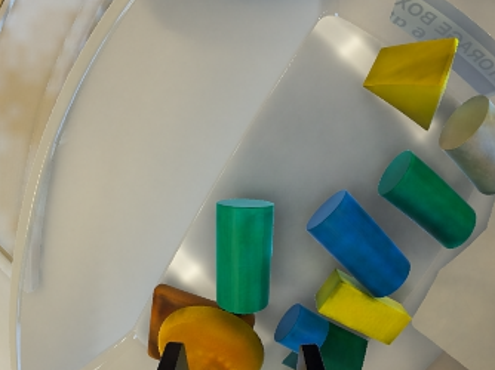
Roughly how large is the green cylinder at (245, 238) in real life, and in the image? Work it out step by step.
Real size ≈ 6.3 cm
Opposite edges: (245, 198), (245, 313)
Apparent size = 313 - 198 = 115 px
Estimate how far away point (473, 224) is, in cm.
11.3
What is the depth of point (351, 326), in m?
0.137
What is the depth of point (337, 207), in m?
0.123
